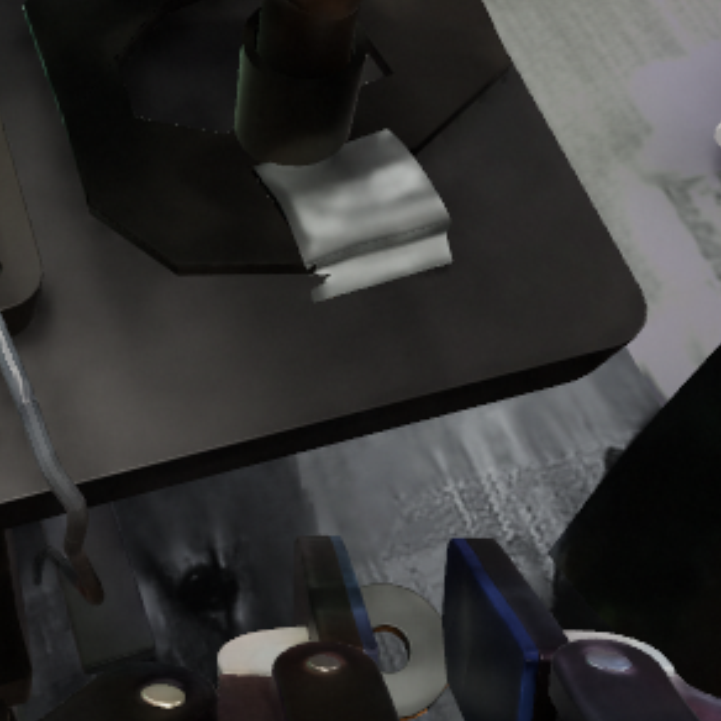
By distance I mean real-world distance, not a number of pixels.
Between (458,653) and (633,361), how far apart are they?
3.965 ft

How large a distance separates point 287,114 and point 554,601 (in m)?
0.957

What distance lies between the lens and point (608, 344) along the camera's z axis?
0.978ft

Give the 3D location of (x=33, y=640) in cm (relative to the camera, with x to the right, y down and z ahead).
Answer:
(-32.0, 27.6, 105.3)

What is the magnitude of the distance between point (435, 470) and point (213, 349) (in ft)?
3.143

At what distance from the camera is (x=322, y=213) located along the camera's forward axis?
296 mm

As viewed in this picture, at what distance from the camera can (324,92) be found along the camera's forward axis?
0.925 feet

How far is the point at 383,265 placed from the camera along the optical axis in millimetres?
299

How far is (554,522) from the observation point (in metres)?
1.213

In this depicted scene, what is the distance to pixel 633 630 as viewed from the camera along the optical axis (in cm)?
112.0

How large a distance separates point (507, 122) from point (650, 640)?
0.873m

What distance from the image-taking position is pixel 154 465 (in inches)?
10.26

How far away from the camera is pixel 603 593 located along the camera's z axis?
1124 mm

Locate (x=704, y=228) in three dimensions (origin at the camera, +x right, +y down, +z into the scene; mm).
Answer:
(415, -159, 1452)

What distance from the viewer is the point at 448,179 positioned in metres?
0.319

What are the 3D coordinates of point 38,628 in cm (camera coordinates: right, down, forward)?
(-31.7, 26.5, 106.0)
